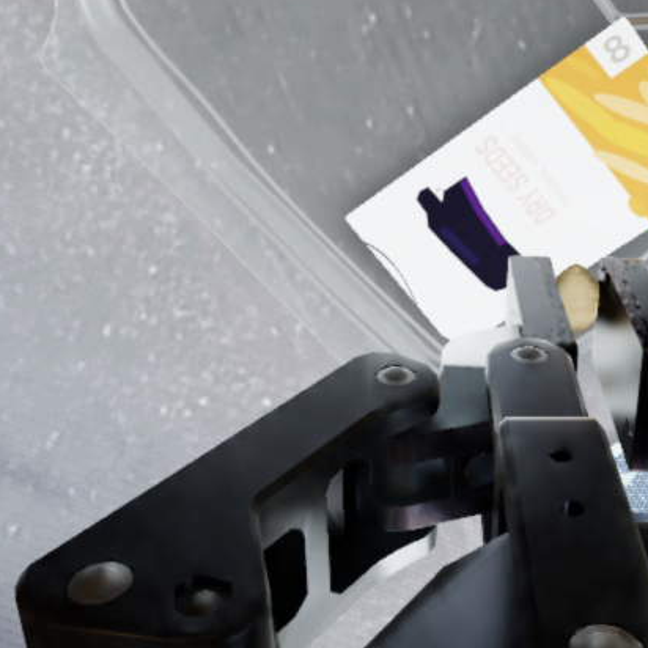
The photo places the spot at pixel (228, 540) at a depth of 9.4cm.
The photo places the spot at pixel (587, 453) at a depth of 9.7cm.
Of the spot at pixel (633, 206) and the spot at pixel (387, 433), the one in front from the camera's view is the spot at pixel (387, 433).
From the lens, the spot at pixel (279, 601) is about 11.3cm away.
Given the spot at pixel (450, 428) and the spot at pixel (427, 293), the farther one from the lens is the spot at pixel (427, 293).
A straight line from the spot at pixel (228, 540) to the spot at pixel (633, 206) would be 17.7cm long.
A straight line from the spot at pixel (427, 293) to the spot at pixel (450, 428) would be 13.9cm long.
